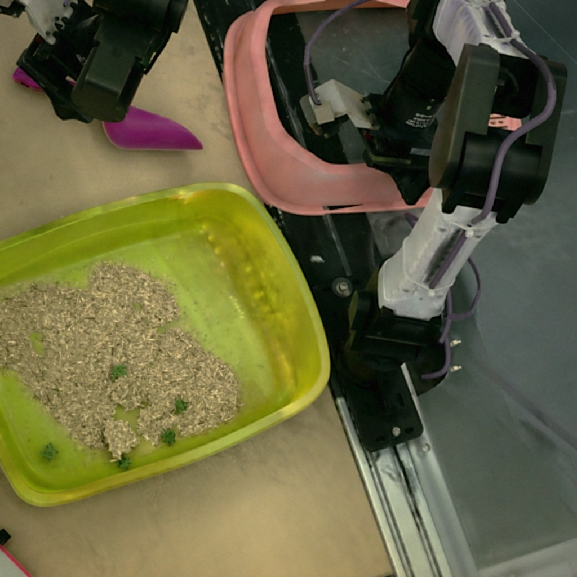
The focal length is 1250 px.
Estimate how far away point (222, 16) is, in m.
1.535
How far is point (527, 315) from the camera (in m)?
1.486
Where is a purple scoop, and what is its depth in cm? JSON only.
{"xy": [136, 134], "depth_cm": 140.6}
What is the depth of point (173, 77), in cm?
149.6
